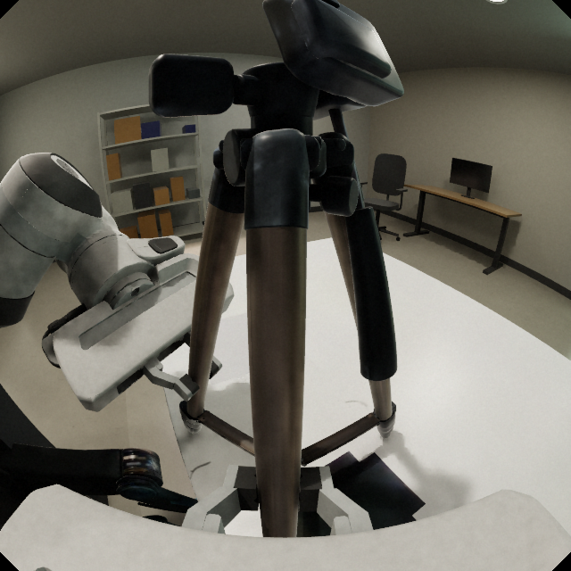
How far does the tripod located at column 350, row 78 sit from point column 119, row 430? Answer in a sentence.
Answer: The distance is about 1.45 m.
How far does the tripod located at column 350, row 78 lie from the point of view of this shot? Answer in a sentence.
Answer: The tripod located at column 350, row 78 sits about 0.06 m away.
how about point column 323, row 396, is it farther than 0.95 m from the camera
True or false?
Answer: False.
